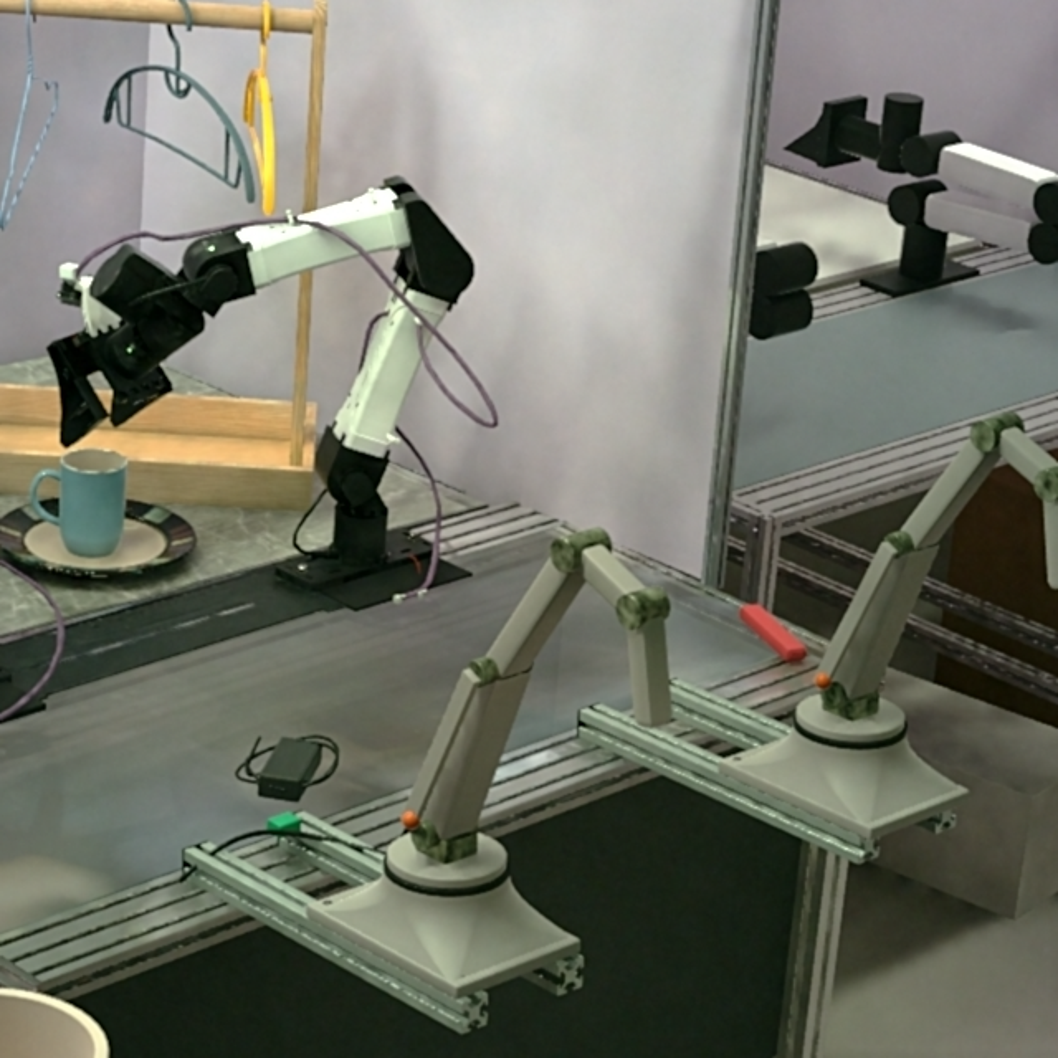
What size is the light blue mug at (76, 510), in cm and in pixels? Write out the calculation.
True size: about 12.0 cm
Edge pixels: (74, 555), (80, 449)
Size in pixels = sqrt((80 - 74)^2 + (555 - 449)^2) = 106 px
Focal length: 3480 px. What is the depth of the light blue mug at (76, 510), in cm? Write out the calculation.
Distance from the camera = focal length * true size / size in pixels = 3480 * 12.0 / 106 = 394.0 cm
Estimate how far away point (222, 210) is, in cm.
447.7
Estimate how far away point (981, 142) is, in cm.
542.2
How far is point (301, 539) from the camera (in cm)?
405.5
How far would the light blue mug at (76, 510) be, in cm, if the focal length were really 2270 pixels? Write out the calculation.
Distance from the camera = focal length * true size / size in pixels = 2270 * 12.0 / 106 = 257.0 cm
